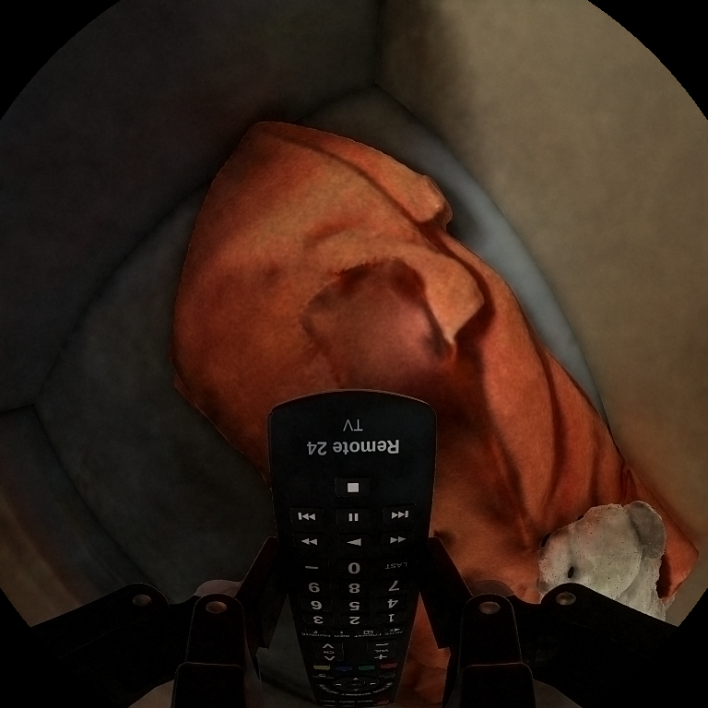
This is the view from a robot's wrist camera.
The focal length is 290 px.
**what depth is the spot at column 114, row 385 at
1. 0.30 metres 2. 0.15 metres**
2.

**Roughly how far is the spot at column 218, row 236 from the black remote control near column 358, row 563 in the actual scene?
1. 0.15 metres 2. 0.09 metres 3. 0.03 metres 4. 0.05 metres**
1.

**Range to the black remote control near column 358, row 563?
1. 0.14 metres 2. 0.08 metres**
2.

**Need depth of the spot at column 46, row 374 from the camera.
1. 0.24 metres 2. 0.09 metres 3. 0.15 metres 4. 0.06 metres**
3.

